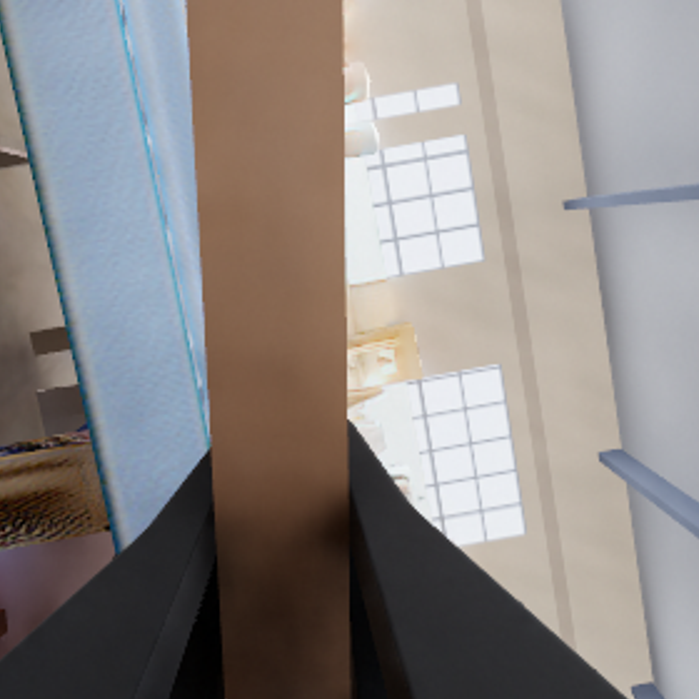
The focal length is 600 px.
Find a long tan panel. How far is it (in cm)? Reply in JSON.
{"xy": [288, 395], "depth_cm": 7.8}
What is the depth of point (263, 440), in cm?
7.9
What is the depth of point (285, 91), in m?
0.071
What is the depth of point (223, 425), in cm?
7.8
